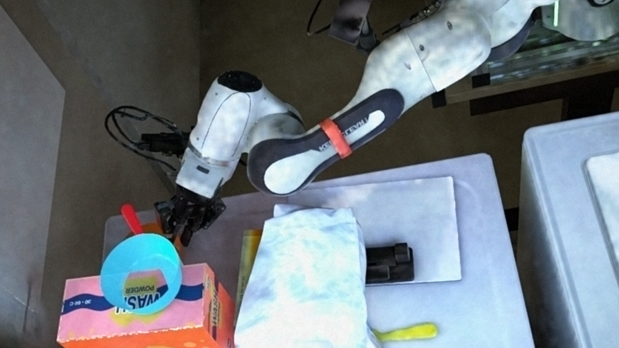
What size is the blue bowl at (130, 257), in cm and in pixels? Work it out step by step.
True span ≈ 12.0 cm
Edges: (100, 273), (181, 273)
Apparent span = 181 - 100 = 81 px
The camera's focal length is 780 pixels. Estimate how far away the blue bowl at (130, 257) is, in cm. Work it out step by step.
Depth = focal length · true span / apparent span = 780 · 12.0 / 81 = 115.6 cm
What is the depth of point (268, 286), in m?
1.17
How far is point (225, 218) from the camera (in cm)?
144.0
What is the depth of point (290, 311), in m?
1.16
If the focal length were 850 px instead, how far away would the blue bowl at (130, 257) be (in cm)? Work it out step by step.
Depth = focal length · true span / apparent span = 850 · 12.0 / 81 = 125.9 cm
